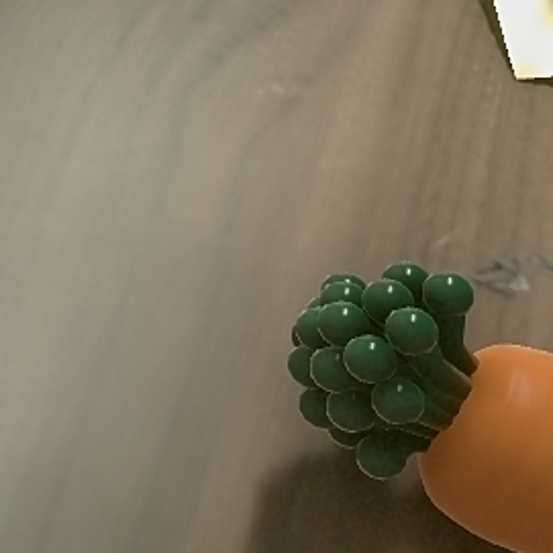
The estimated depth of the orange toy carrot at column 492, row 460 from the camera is 26.9 cm.
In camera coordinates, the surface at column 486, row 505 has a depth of 27.3 cm.
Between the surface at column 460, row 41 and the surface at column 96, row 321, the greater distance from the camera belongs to the surface at column 460, row 41.
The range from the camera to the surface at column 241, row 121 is 35.3 cm.
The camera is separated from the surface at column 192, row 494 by 28.3 cm.
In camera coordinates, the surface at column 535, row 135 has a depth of 38.1 cm.
